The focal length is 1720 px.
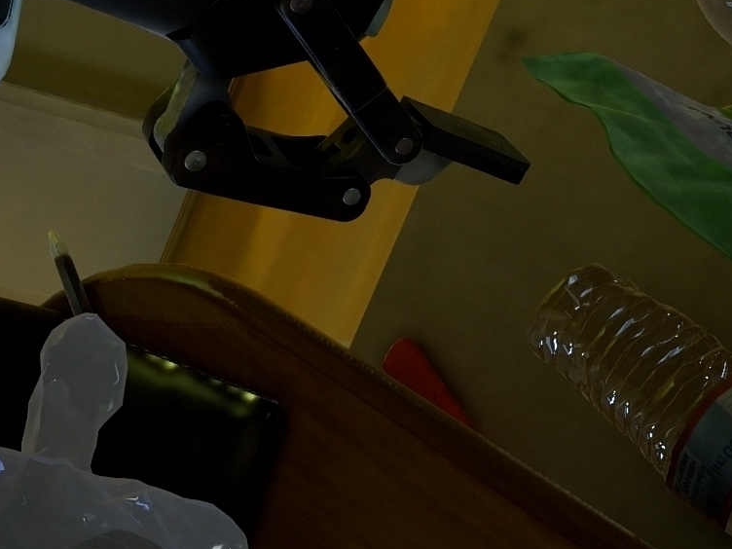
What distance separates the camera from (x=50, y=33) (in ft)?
6.856

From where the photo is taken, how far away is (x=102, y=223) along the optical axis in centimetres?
226.4

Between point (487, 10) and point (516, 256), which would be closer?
point (516, 256)

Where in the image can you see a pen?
[60,260]

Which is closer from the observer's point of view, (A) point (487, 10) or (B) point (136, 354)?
(B) point (136, 354)

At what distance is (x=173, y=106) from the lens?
1.461 feet

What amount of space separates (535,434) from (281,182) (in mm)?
385

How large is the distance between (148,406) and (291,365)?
0.076 metres

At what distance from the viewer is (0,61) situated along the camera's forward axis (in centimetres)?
33.3

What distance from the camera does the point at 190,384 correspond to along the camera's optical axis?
0.736m

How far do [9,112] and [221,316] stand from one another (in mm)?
1399

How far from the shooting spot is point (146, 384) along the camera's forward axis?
752 millimetres

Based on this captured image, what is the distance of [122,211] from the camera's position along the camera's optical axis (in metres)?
2.277

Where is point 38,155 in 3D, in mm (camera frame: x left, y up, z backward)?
(407, 148, -2153)

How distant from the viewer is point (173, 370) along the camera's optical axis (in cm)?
74.8

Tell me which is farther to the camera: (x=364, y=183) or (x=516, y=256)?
(x=516, y=256)

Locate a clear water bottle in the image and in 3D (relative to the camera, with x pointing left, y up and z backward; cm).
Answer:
(719, 461), at (-14.1, -7.5, -68.5)

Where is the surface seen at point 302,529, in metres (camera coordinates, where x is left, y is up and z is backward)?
(0.026, -0.102, -0.692)

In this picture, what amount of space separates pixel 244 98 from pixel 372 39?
0.756 feet
